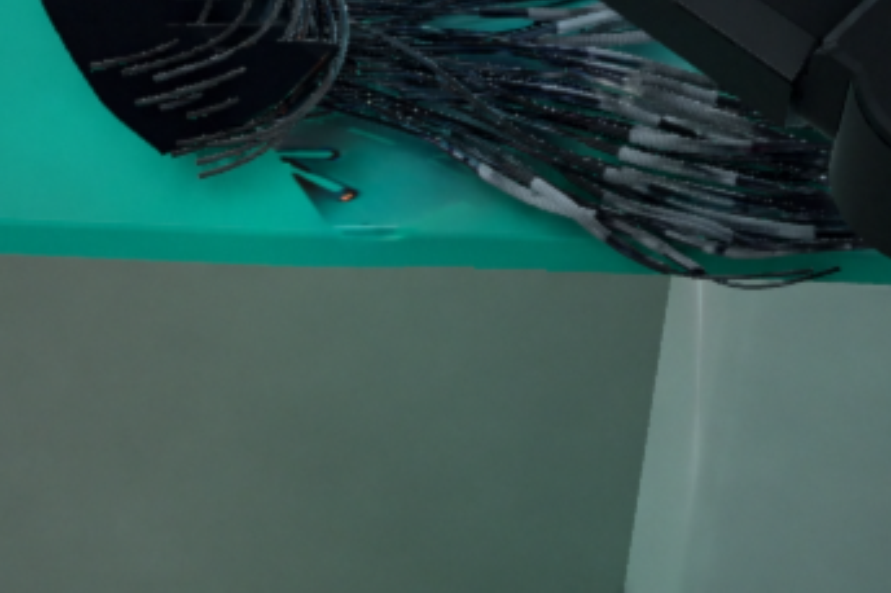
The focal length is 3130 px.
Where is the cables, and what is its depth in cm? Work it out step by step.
Position in the image: (558, 14)
Opposite edges: (378, 7), (590, 13)
Apparent size = sqrt((590 - 378)^2 + (13 - 7)^2) = 212 px
Physical size: about 14.2 cm
Distance from the camera = focal length * physical size / apparent size = 3130 * 14.2 / 212 = 209.7 cm
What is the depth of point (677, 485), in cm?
245.5
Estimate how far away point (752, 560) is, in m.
2.413
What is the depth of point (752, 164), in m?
2.003
